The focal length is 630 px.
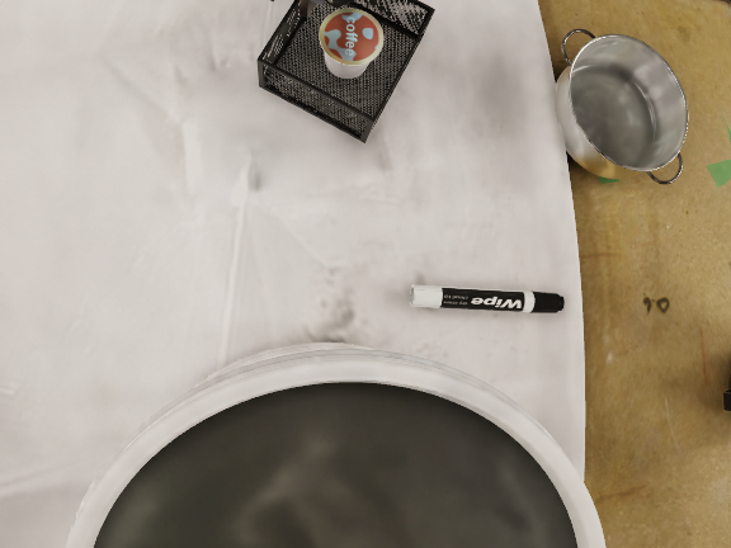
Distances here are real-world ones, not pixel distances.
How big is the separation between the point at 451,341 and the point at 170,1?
0.375 m

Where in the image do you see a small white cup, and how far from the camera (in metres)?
(342, 50), 0.463 metres

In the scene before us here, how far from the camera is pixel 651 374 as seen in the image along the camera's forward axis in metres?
0.526

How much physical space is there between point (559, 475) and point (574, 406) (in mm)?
198

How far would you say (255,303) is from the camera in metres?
0.485

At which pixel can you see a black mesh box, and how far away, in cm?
[276, 61], 49.8 cm

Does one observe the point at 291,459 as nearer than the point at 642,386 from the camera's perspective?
Yes

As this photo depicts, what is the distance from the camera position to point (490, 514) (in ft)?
1.049

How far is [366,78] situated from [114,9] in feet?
0.758

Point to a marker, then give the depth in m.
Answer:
(508,301), 0.494 m

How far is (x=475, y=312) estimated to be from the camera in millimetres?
507

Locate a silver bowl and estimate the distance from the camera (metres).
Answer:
(602, 119), 0.539 metres

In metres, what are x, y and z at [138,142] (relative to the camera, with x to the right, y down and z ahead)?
(-0.184, -0.107, 0.484)

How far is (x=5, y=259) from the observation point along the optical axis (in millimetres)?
460

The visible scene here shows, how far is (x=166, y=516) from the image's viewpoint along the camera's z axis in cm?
29.9

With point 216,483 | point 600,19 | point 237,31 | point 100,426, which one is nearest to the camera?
point 216,483

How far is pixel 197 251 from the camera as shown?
48.2 centimetres

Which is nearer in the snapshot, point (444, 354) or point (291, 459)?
point (291, 459)

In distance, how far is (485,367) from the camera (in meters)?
0.505

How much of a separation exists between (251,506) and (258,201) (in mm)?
260

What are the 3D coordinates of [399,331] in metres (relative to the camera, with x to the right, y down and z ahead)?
(0.027, 0.045, 0.498)
